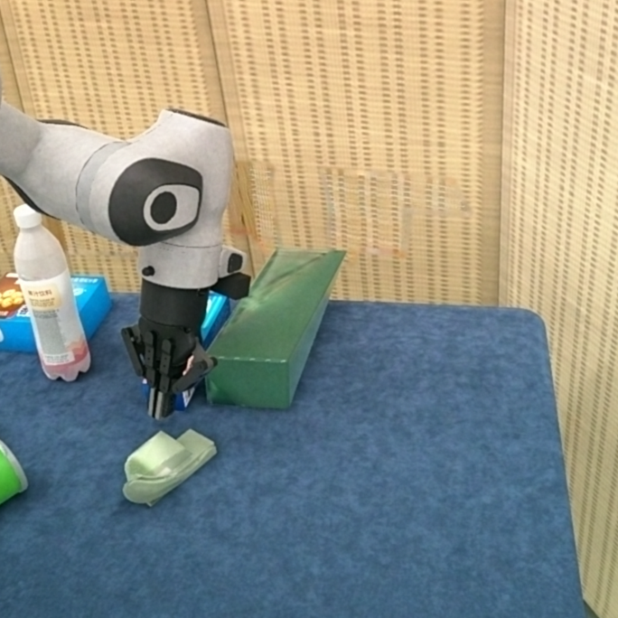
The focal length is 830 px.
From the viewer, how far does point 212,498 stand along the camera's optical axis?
96.4cm

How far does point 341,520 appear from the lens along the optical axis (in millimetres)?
926

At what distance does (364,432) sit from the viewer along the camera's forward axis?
3.411 feet

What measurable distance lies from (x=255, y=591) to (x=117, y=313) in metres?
0.564

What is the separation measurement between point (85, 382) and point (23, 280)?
172 millimetres

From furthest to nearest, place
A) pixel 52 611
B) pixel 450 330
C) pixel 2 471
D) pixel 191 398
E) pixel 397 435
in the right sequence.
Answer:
1. pixel 450 330
2. pixel 191 398
3. pixel 397 435
4. pixel 2 471
5. pixel 52 611

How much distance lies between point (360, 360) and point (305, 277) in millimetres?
142

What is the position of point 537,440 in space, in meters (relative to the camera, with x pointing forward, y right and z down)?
(1.012, 0.279, 0.161)

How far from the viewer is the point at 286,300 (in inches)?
44.89

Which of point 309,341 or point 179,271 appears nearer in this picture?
point 179,271

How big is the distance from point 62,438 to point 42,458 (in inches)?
1.49

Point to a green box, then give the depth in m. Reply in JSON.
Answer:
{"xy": [285, 294], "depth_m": 1.151}

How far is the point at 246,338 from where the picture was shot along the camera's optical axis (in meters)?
1.074

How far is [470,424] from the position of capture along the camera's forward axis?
3.418 feet

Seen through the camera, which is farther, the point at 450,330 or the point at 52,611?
the point at 450,330

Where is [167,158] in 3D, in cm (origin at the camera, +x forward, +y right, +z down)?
(79.4, -13.5, -14.4)

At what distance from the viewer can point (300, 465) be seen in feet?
3.276

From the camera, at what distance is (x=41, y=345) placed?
111.8 cm
